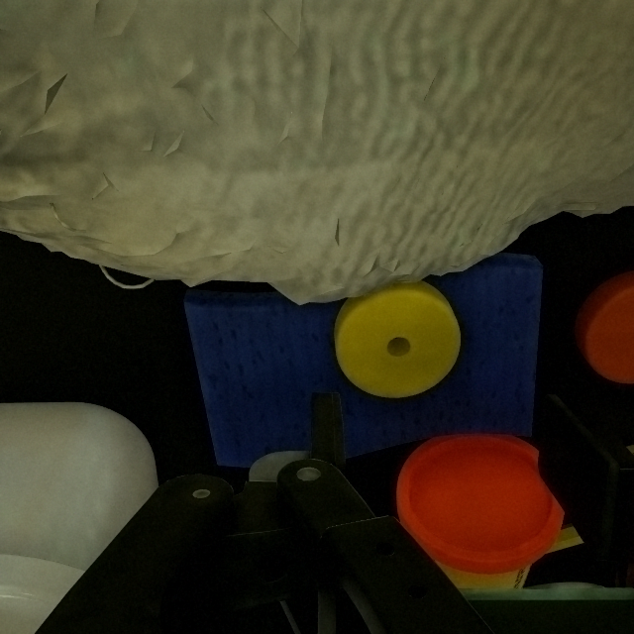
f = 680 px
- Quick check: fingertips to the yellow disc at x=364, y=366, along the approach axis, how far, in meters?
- 0.030 meters
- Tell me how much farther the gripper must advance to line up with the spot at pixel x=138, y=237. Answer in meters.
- 0.008 meters
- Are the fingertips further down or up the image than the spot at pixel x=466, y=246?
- down
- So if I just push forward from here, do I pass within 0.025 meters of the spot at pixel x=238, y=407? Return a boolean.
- false
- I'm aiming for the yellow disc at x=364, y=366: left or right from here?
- left
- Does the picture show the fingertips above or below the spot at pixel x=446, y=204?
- below
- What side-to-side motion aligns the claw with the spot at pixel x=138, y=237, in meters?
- 0.073 meters left
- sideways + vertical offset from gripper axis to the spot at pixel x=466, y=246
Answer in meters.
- 0.011 meters right, then 0.040 meters up
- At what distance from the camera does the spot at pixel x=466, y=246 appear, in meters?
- 0.182 meters
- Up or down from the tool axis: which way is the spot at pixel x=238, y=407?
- down
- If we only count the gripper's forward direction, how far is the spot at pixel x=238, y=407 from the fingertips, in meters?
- 0.044 meters
